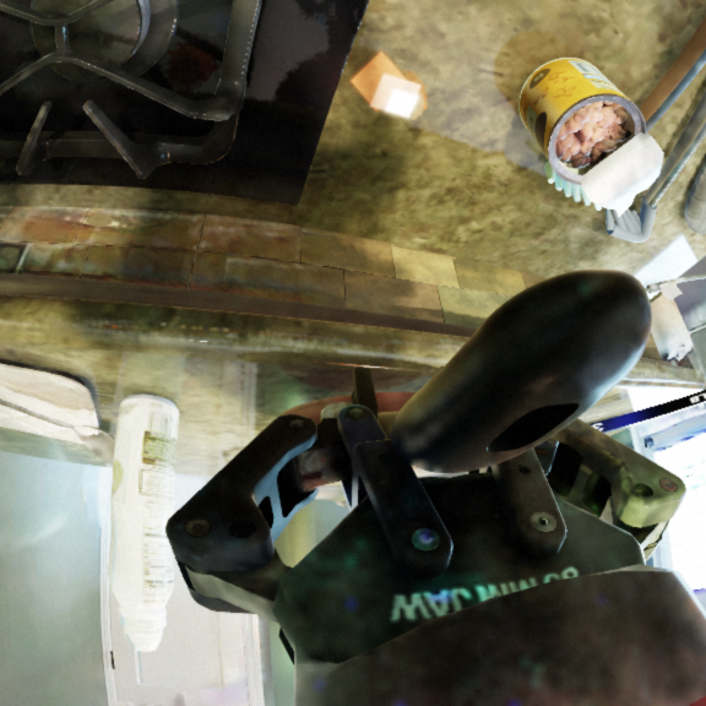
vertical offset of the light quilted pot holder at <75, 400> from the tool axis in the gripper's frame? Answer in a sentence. I'd say 0.057 metres down.
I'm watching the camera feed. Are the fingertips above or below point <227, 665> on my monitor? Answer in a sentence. The fingertips appear above point <227, 665> in the image.
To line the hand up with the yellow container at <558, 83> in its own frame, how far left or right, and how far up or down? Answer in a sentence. It's 0.127 metres right and 0.177 metres up.
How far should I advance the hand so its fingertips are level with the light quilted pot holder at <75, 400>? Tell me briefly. 0.095 metres along the approach axis.
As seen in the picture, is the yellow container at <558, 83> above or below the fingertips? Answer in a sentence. In the picture, the yellow container at <558, 83> is above the fingertips.
